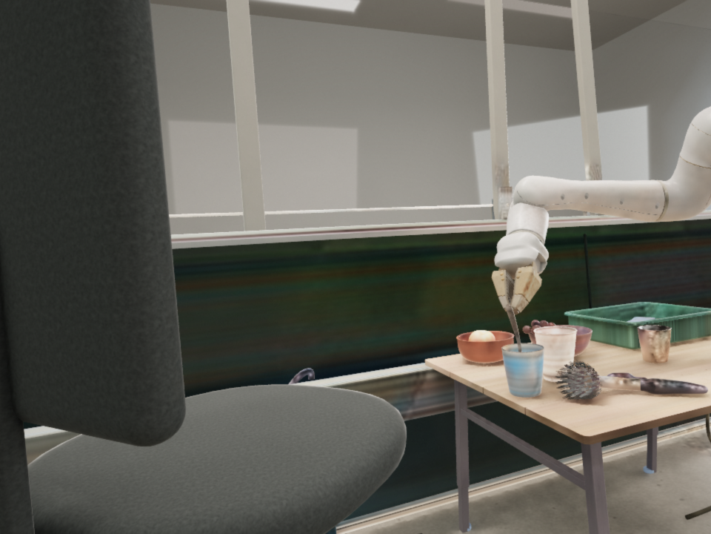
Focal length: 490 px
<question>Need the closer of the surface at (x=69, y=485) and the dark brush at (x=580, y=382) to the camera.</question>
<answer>surface at (x=69, y=485)</answer>
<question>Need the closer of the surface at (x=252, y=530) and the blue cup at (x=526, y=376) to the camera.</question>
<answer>surface at (x=252, y=530)</answer>
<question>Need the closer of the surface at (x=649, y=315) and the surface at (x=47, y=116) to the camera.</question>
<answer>surface at (x=47, y=116)</answer>
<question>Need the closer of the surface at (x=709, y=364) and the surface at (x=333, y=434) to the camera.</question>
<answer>surface at (x=333, y=434)</answer>
